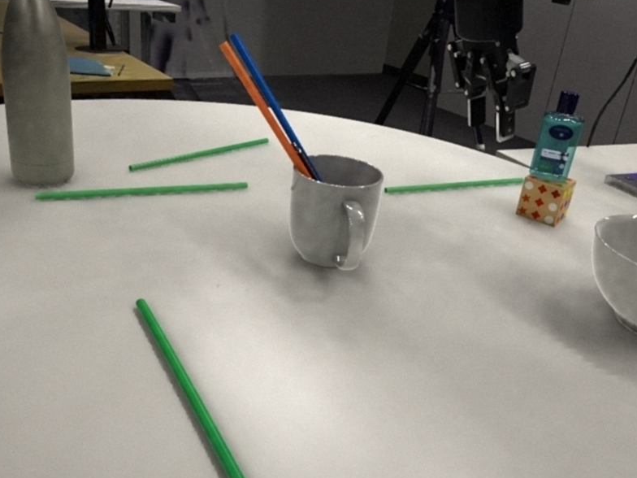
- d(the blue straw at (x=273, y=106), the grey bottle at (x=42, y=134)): 28 centimetres
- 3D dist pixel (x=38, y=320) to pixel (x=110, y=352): 7 centimetres
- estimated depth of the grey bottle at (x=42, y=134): 69 centimetres
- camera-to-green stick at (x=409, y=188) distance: 84 centimetres
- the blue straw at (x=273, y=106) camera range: 60 centimetres
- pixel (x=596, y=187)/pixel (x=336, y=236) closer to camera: pixel (x=336, y=236)
